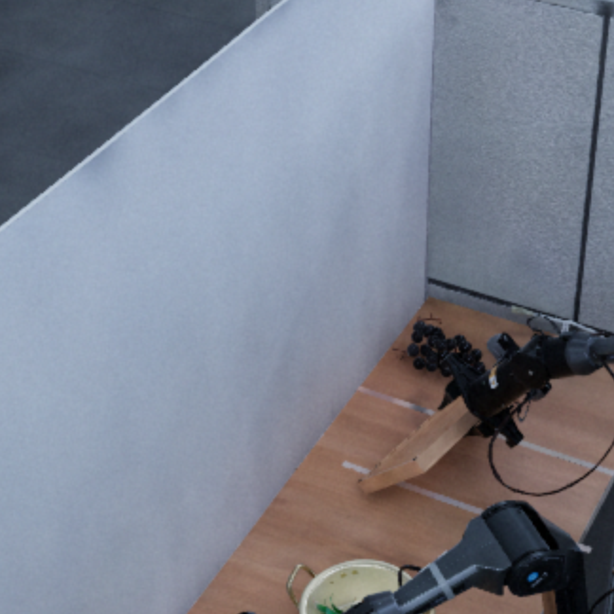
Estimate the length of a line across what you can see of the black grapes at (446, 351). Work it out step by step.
Physical span: about 7.8 cm
Edges: (432, 371), (460, 333)
Span in the image = sqrt((460 - 432)^2 + (371 - 333)^2) = 47 px
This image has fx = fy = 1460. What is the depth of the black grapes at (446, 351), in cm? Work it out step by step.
Distance from the camera = focal length * physical span / span in the image = 1460 * 7.8 / 47 = 242.3 cm
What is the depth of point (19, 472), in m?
1.53
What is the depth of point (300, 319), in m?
2.11
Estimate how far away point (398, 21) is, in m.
2.13
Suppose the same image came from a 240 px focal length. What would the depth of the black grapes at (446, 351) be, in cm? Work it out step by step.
Distance from the camera = focal length * physical span / span in the image = 240 * 7.8 / 47 = 39.8 cm
